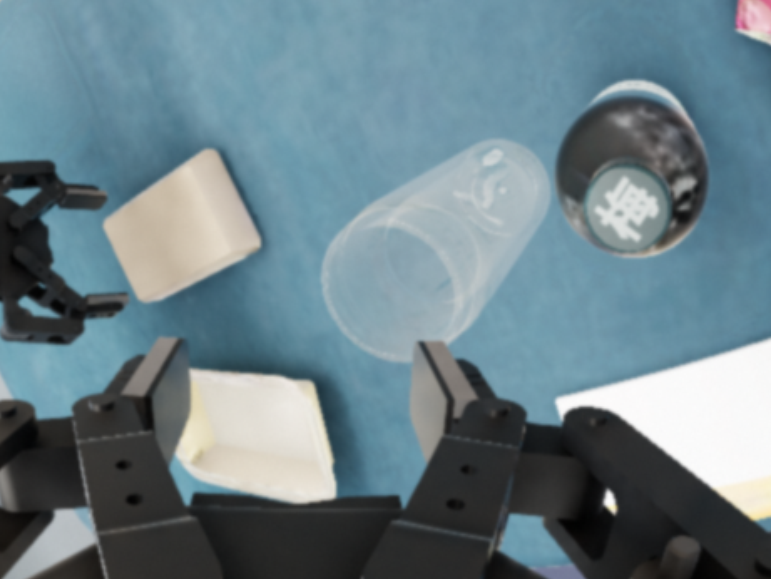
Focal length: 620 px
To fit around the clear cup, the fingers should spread six centimetres.
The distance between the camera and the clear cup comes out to thirty-two centimetres.
